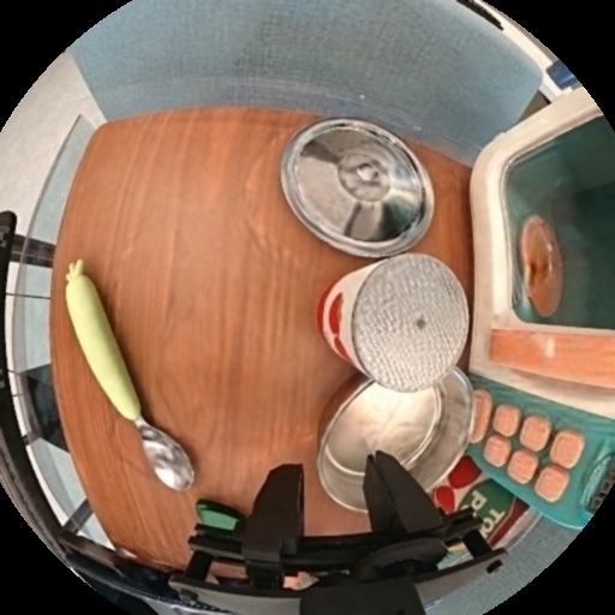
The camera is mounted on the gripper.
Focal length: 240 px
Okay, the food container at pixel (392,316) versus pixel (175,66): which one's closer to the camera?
The food container at pixel (392,316)
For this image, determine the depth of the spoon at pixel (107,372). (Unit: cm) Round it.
10 cm
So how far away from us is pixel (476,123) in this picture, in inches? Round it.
7 in
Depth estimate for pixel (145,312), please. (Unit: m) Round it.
0.11 m
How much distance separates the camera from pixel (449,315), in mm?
72 mm
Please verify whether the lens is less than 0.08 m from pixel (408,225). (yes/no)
No
